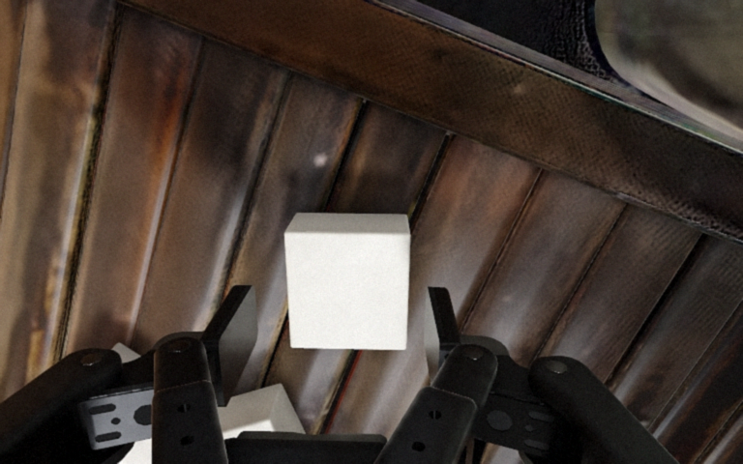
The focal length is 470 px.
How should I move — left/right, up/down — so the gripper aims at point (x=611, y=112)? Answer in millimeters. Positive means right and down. 99, -65
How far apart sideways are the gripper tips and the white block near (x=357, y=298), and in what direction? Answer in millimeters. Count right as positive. 5
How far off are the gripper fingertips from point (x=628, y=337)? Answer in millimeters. 137
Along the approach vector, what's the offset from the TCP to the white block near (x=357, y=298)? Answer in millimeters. 12
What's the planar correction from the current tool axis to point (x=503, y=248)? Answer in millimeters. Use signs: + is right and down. 67, -7
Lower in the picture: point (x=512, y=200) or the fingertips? the fingertips
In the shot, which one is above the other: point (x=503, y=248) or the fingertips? point (x=503, y=248)
